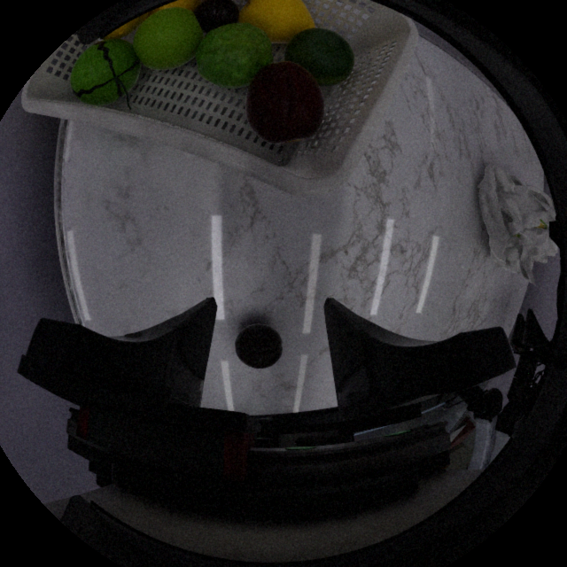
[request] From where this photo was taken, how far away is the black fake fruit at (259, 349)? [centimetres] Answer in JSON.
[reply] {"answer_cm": 24.3}
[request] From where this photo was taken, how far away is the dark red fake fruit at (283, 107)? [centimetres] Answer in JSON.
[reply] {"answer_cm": 14.1}
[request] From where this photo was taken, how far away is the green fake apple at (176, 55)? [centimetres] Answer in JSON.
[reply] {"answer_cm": 11.8}
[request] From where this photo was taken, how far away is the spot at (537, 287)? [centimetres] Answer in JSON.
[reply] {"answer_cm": 40.5}
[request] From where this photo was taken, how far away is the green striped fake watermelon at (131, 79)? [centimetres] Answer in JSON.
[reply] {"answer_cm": 12.4}
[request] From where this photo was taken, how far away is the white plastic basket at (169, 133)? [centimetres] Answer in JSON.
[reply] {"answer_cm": 11.0}
